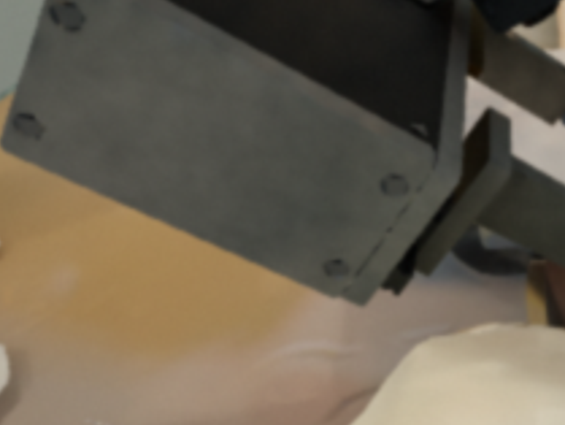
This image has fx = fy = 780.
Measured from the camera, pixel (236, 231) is 0.17 m away.
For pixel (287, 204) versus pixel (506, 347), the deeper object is pixel (506, 347).
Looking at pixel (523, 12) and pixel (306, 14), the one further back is pixel (523, 12).
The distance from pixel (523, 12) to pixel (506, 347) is 0.10 m.
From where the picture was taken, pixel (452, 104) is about 0.17 m away.
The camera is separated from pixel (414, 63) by 0.18 m.
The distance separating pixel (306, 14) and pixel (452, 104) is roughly 0.04 m.
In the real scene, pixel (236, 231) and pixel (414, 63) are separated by 0.05 m, point to point.
